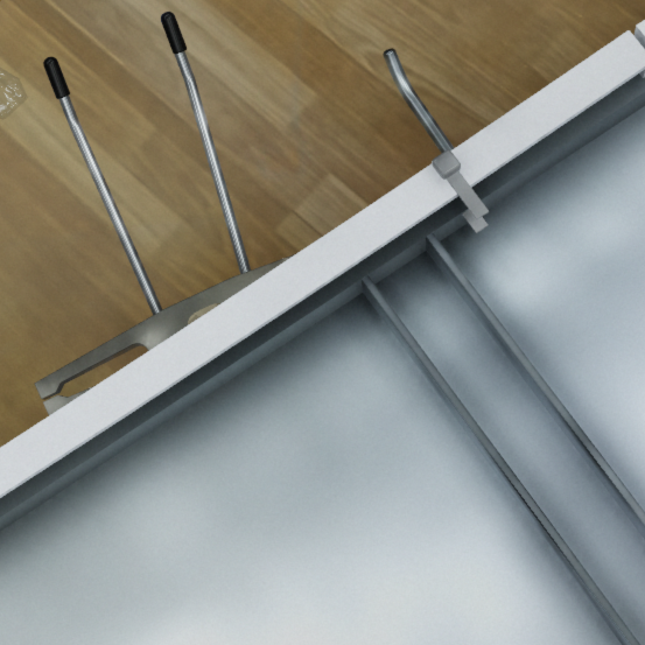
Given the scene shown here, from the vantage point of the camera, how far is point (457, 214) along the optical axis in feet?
1.691

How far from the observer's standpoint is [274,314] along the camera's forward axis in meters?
0.501

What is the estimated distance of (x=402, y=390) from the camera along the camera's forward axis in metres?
0.516

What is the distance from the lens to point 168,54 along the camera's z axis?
0.966m

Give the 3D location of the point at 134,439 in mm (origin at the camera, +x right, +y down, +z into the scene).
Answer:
(-51, 32, 512)

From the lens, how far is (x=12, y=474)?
1.618ft

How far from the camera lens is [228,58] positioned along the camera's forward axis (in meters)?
0.963

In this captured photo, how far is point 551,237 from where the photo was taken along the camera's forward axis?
20.68 inches

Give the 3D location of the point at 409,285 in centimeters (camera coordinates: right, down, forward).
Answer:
(2.4, -1.0, 52.4)

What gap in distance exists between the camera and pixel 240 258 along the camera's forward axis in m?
0.580

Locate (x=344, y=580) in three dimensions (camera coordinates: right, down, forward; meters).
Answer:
(0.006, 0.068, 0.503)

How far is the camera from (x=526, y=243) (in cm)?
52.5
